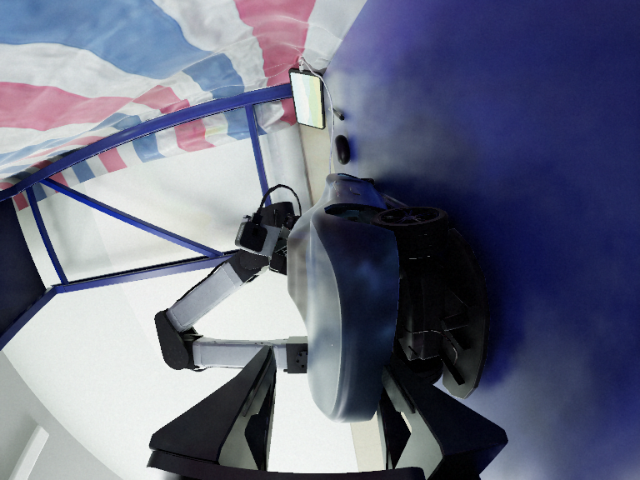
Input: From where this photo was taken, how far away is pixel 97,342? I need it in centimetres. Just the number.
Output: 92.9
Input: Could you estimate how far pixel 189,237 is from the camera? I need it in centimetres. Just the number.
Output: 80.4
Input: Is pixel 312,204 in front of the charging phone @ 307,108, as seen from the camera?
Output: No.
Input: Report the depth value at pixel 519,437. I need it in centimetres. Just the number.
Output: 8.7
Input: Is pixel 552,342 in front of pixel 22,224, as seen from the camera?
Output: Yes.
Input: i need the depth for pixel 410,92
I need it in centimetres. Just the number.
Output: 15.8
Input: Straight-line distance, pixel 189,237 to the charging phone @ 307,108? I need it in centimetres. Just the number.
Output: 49.8
